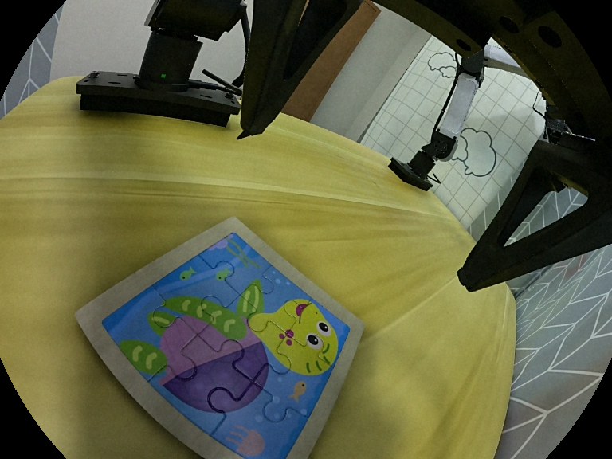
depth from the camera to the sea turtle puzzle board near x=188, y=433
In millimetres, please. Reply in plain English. In this image, the depth of the sea turtle puzzle board near x=188, y=433 is roughly 49 mm.
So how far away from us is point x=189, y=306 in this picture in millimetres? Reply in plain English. In this image, the depth of point x=189, y=306 is roughly 86 mm.
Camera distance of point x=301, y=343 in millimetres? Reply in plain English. From the lens, point x=301, y=343 is about 101 mm away.
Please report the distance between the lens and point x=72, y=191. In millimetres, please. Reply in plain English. The camera is separated from point x=72, y=191 by 86 mm.
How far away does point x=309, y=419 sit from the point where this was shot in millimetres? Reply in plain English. Along the camera's viewing axis, point x=309, y=419 is 74 mm out.
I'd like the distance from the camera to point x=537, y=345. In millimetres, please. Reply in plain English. The camera sees point x=537, y=345 at a depth of 185 mm.
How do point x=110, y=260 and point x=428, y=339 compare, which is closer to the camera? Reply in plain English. When point x=110, y=260 and point x=428, y=339 are compared by distance to the camera, the closer is point x=110, y=260.
